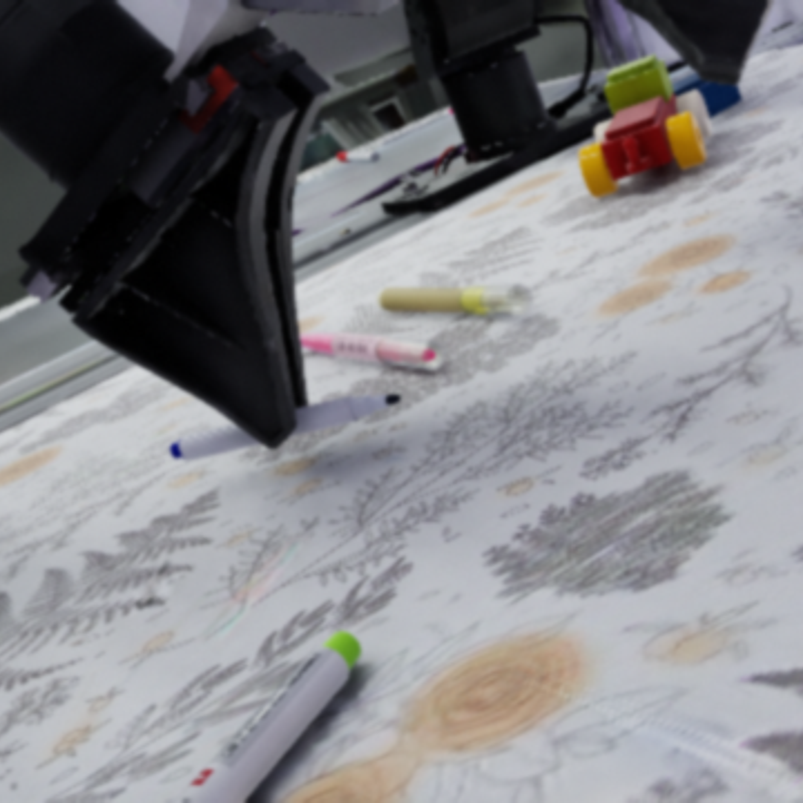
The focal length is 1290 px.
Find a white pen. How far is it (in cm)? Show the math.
Location: (335, 409)
Edges: (296, 422), (401, 397)
Apparent size = sqrt((401 - 296)**2 + (422 - 397)**2) = 108 px
Actual size ~ 3.8 cm
Depth = focal length * actual size / apparent size = 1290 * 3.8 / 108 = 45.4 cm
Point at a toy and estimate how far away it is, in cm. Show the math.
Location: (632, 92)
Edges: (606, 96), (668, 75)
Apparent size = sqrt((668 - 606)**2 + (96 - 75)**2) = 65 px
Actual size ~ 3.6 cm
Depth = focal length * actual size / apparent size = 1290 * 3.6 / 65 = 71.4 cm
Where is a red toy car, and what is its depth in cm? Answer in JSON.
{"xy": [679, 137], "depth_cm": 65.6}
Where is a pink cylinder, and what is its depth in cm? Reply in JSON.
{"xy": [398, 353], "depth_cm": 51.1}
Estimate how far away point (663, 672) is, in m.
0.248
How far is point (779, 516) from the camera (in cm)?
28.8
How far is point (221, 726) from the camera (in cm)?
29.5
